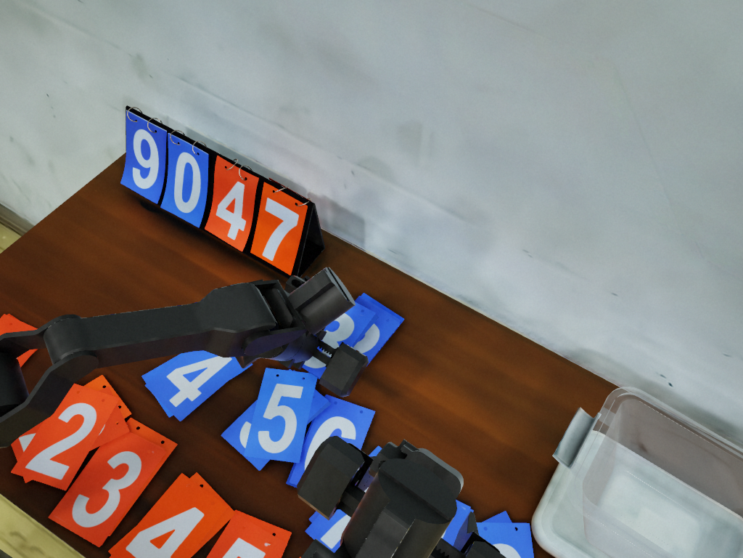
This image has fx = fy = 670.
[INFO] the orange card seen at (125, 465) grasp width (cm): 8
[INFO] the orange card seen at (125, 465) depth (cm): 90
